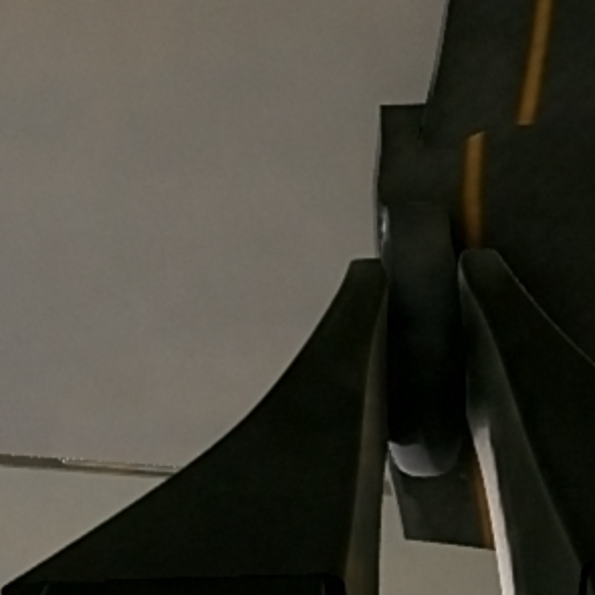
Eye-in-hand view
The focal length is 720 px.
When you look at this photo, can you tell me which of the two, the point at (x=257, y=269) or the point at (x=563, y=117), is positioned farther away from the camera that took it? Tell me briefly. The point at (x=257, y=269) is further away.
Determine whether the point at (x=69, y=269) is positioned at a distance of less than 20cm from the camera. No.
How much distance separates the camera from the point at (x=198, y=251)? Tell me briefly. Around 23.9cm.
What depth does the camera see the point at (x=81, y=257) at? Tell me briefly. About 25.4cm.
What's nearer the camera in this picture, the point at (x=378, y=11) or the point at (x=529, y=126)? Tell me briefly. The point at (x=529, y=126), I think.
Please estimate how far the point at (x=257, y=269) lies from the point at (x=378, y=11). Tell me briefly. It comes to 8.8cm.
